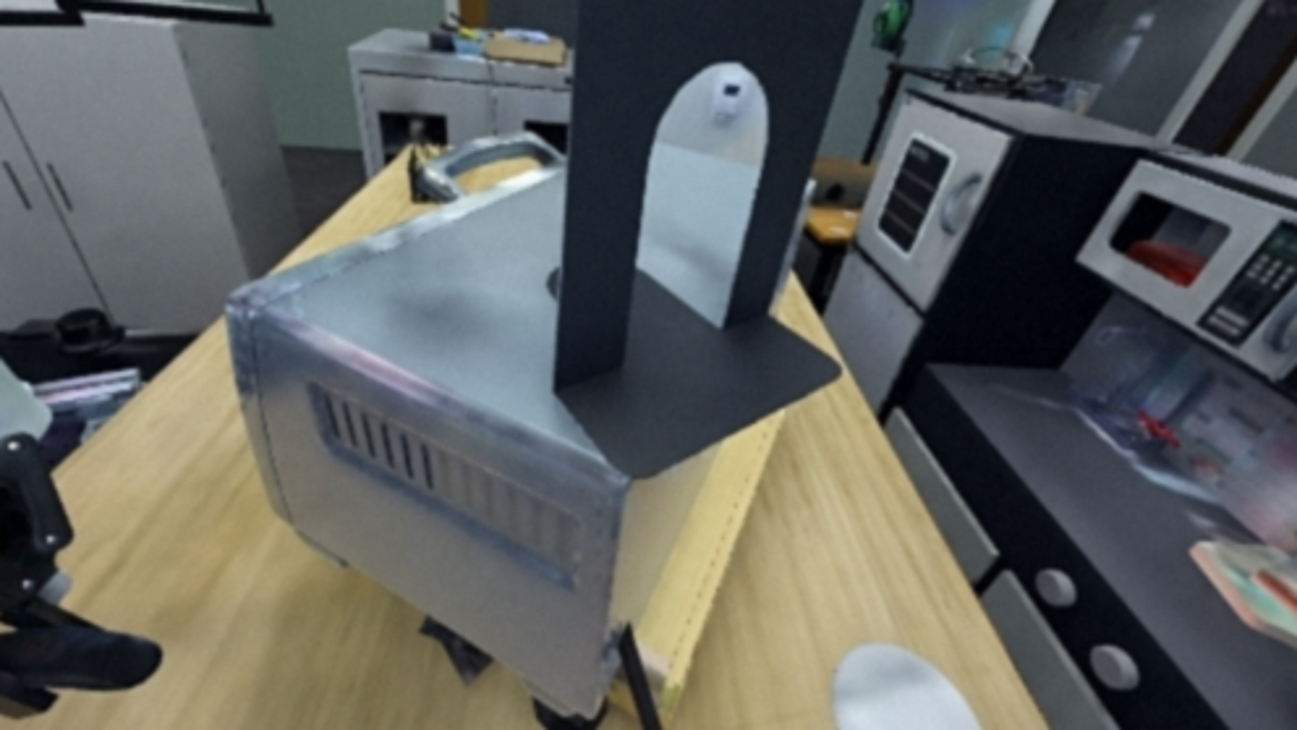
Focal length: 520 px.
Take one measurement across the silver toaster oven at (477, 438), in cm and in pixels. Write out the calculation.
Real span ~ 24.3 cm
Endpoints: (366, 238), (611, 680)
Span in pixels = sqrt((611 - 366)**2 + (680 - 238)**2) = 505 px
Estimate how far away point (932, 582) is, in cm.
41.4
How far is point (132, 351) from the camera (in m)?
0.821
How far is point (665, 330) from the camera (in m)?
0.234
